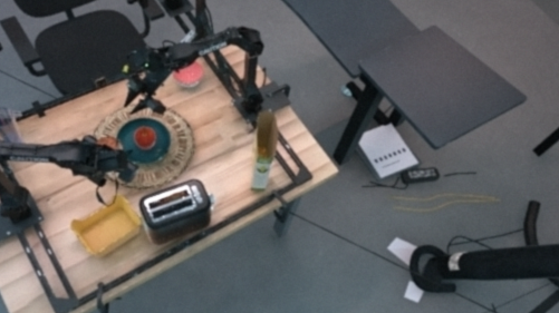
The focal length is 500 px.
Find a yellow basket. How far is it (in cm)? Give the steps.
Location: (93, 236)
Opposite edges: (97, 210), (120, 244)
Size in pixels = √((120 − 97)² + (244 − 210)²) = 41 px
Physical size ≈ 14.5 cm
Distance from the camera = focal length × physical size / size in pixels = 500 × 14.5 / 41 = 176.8 cm
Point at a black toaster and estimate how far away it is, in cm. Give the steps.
Location: (199, 215)
Opposite edges: (143, 223), (215, 198)
Size in pixels = √((215 − 143)² + (223 − 198)²) = 76 px
Physical size ≈ 25.0 cm
Distance from the camera = focal length × physical size / size in pixels = 500 × 25.0 / 76 = 164.5 cm
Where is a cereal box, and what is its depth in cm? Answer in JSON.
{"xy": [269, 137], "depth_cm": 184.0}
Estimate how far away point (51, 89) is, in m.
2.851
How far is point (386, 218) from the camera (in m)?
2.807
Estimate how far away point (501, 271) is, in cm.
242.5
